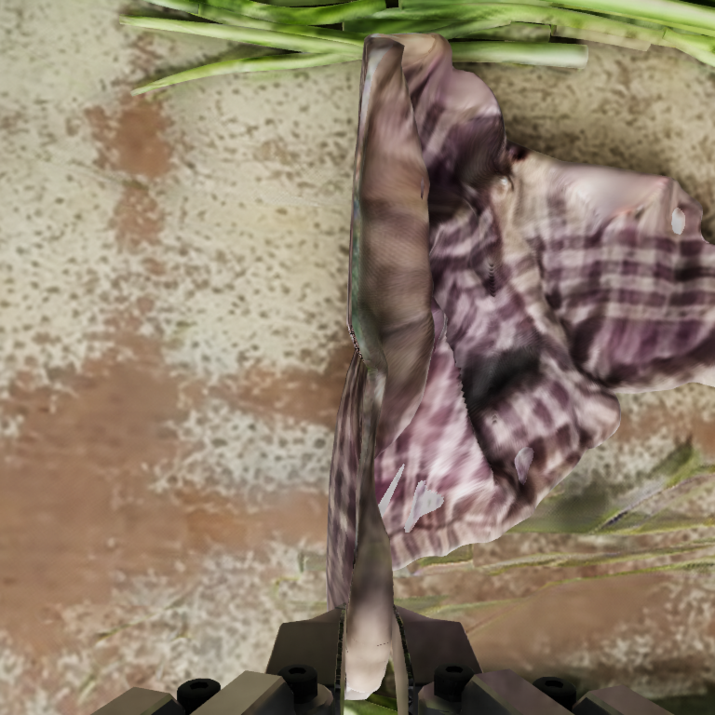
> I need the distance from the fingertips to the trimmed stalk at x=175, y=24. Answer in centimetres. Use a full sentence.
Measured from the fingertips, the trimmed stalk at x=175, y=24 is 21.6 cm away.
